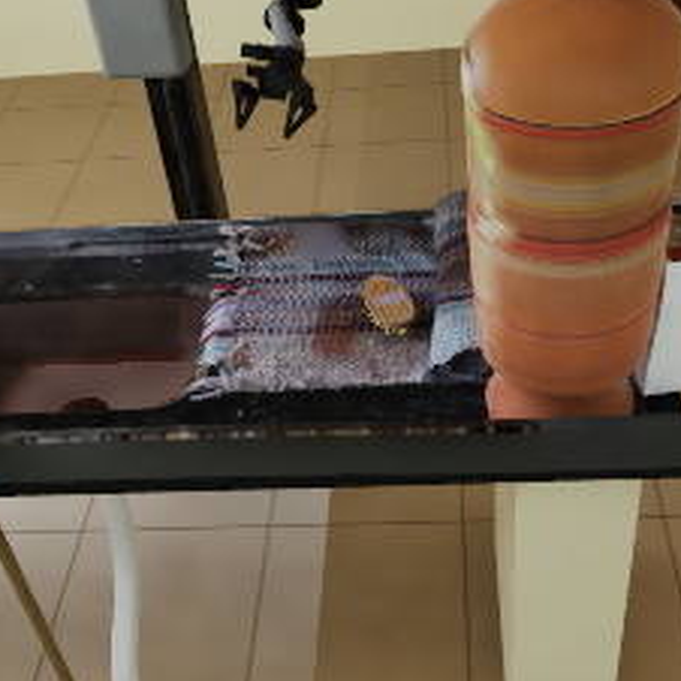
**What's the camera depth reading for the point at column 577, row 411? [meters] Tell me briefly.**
Close to 1.29 m.

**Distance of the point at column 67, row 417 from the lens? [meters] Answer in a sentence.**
Its depth is about 1.47 m.

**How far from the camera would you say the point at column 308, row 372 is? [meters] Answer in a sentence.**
It's 1.49 m away.

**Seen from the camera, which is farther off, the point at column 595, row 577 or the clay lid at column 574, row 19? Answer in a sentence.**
The farther one is the point at column 595, row 577.

